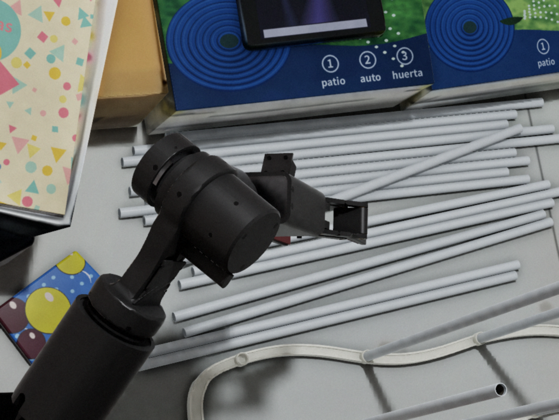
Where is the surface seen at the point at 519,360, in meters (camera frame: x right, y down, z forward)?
(0.284, 0.177, 1.876)

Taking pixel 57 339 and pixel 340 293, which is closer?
pixel 57 339

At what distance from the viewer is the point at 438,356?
1830 mm

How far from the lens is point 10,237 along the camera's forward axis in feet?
5.139

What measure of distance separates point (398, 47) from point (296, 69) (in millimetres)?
128

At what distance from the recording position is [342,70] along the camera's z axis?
68.87 inches

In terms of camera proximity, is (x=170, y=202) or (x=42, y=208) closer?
(x=170, y=202)

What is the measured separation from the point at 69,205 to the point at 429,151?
50.7 cm

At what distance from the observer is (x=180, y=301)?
69.02 inches

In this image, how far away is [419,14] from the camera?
179.6 centimetres

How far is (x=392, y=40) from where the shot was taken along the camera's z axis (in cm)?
177.8

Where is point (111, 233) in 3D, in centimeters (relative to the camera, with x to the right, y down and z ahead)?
(-18.5, 2.6, 174.4)

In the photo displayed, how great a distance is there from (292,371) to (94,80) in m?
0.409

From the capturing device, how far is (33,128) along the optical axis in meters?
1.567

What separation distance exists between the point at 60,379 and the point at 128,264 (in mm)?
555

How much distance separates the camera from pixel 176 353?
1.728 metres

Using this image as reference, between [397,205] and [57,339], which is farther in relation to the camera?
[397,205]

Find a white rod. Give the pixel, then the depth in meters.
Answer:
[414, 338], 1.665 meters
